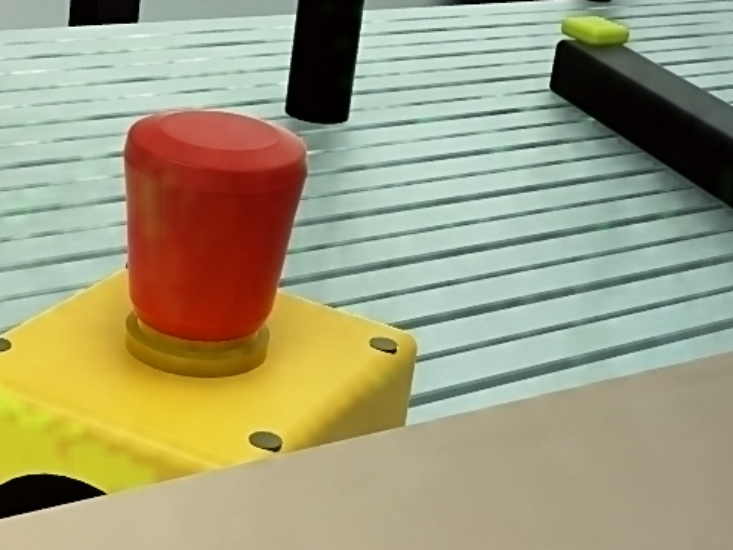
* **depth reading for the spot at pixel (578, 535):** 156 mm
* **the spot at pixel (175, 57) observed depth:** 736 mm
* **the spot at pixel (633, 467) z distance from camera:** 171 mm
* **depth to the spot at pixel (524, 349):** 496 mm
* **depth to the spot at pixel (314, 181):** 609 mm
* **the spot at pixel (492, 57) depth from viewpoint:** 811 mm
